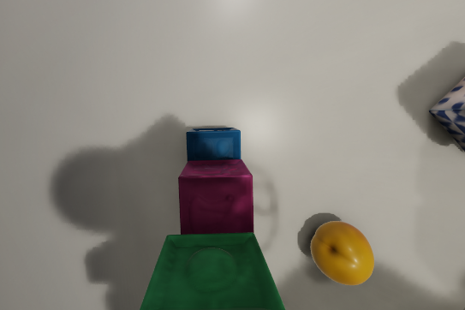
the blue block at 217,138 est. width - 5 centimetres
shallower of the blue block at 217,138 and the green block at 227,281 - The green block
